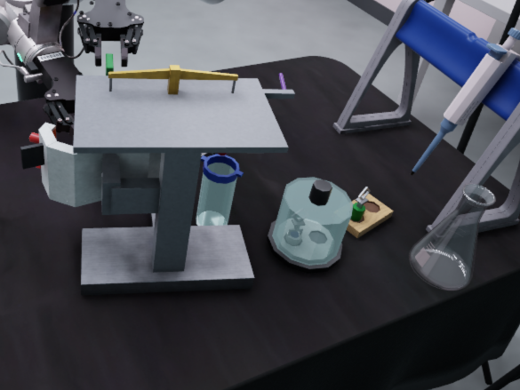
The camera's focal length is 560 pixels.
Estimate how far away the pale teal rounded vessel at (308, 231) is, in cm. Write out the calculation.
Real size ≈ 11.8 cm
Edges: (300, 262), (324, 180)
Size in pixels = √((324 - 300)² + (262 - 180)²) = 85 px
Distance from the camera = focal length × real size / size in pixels = 560 × 11.8 / 85 = 77.7 cm
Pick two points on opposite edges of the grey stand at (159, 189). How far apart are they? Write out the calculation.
Real size ≈ 27.9 cm
Edges: (155, 69), (164, 292)
Size in pixels = √((164 - 155)² + (292 - 69)²) = 223 px
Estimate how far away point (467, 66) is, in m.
0.824
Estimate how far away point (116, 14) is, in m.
0.770
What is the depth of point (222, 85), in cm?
71.0
